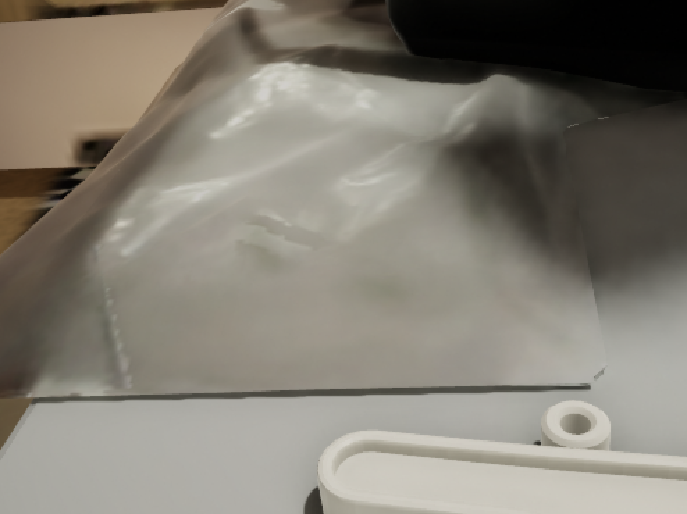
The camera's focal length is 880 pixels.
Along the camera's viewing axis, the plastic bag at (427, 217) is 205mm out.
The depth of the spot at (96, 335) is 187mm.
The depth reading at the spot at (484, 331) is 173mm.
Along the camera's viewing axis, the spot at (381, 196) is 215mm out.
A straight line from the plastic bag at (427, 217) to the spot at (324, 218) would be 25mm long.
